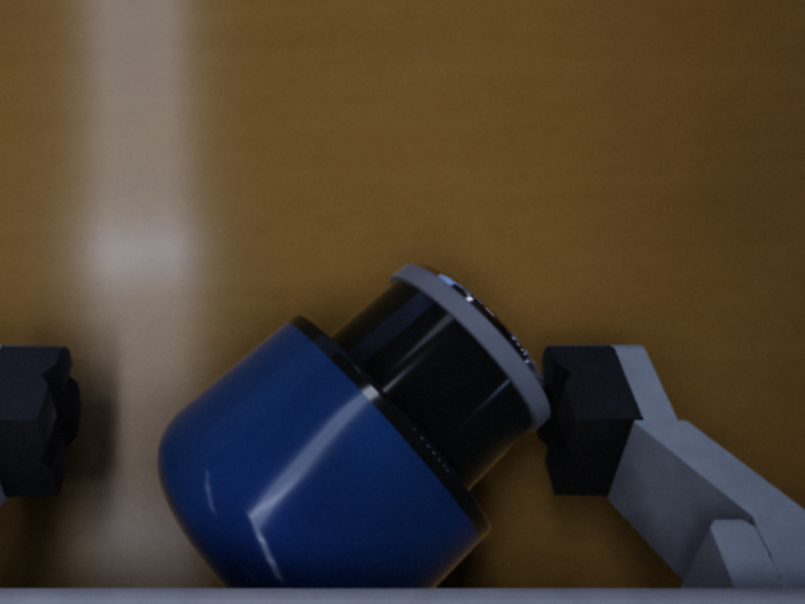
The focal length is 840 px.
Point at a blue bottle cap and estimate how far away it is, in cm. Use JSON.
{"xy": [312, 445], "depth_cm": 10.7}
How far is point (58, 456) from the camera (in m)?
0.130
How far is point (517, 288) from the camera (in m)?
0.155
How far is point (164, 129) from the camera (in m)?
0.161
